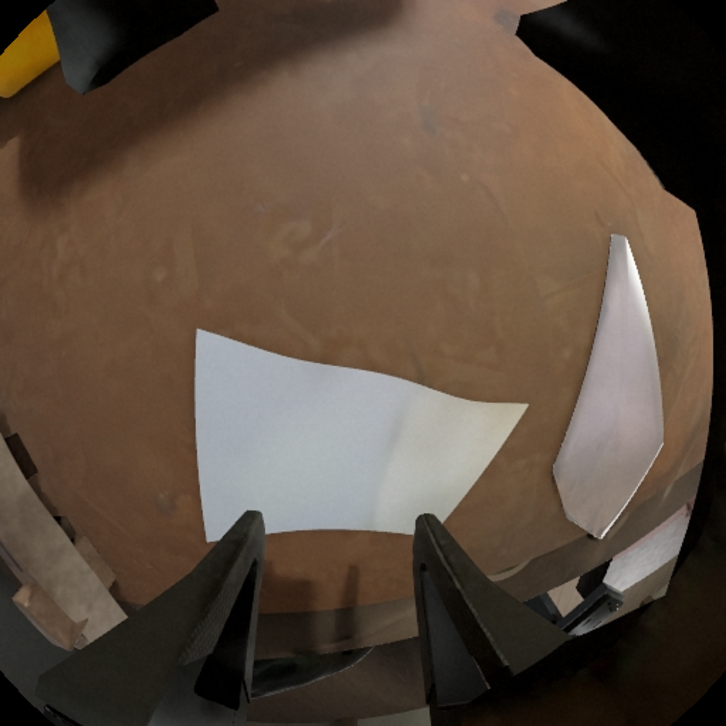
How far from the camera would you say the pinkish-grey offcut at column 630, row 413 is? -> 7.5 inches
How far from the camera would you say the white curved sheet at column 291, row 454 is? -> 7.0 inches
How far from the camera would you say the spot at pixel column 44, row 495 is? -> 7.0 inches
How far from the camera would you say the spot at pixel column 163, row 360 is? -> 6.5 inches
